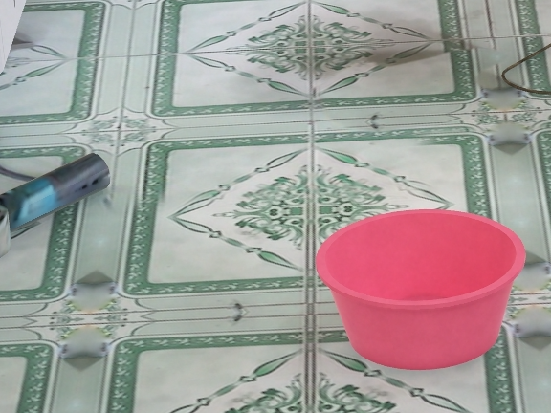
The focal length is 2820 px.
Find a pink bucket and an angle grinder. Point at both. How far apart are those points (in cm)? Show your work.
Pink bucket: pixel (426, 297), depth ≈ 383.8 cm
Angle grinder: pixel (50, 196), depth ≈ 409.8 cm
Gap in the image plane ≈ 55.8 cm
Depth gap = 409.8 − 383.8 = 26.0 cm
Total distance = √(gap in the image plane² + depth gap²) = √(55.8² + 26.0²) = 61.6 cm
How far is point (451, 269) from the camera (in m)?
3.83
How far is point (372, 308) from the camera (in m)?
3.62
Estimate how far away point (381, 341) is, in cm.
365.2
